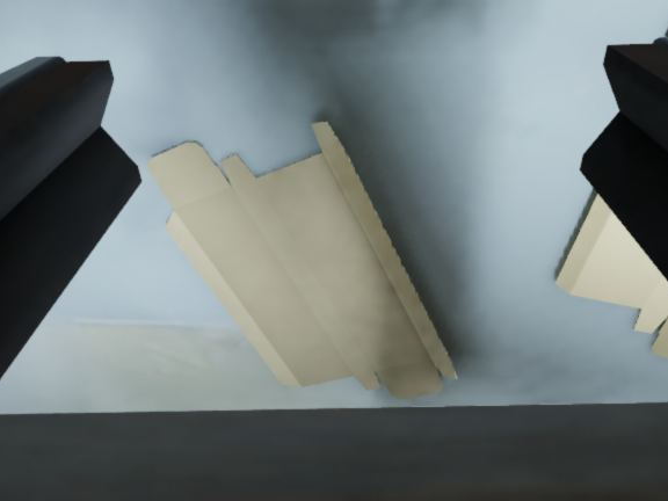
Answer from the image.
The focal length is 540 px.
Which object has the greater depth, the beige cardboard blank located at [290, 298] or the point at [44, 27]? the beige cardboard blank located at [290, 298]
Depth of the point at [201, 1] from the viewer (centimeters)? around 16.2cm
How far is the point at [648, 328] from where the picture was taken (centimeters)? around 20.2cm
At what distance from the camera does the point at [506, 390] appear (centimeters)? around 23.5cm
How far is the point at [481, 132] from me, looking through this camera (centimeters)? around 17.0cm
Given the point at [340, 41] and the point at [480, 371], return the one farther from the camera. the point at [480, 371]
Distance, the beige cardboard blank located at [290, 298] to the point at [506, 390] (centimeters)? around 10.2cm
